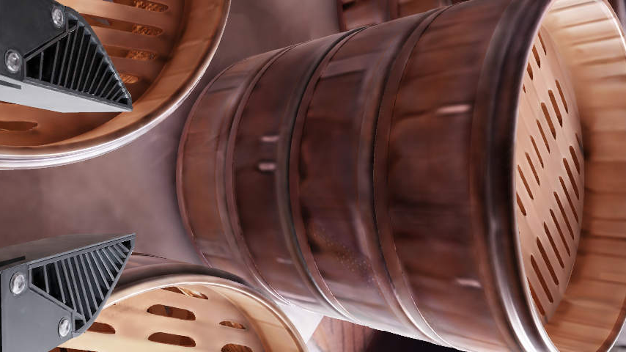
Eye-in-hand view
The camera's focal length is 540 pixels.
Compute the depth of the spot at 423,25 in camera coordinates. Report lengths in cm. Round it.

around 29 centimetres

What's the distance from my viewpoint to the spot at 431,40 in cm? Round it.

around 27 centimetres

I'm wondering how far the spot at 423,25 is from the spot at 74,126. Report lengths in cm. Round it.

around 19 centimetres

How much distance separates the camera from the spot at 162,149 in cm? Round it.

around 39 centimetres

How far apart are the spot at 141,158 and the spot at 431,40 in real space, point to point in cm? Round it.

around 22 centimetres

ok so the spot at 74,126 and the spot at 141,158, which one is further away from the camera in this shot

the spot at 141,158

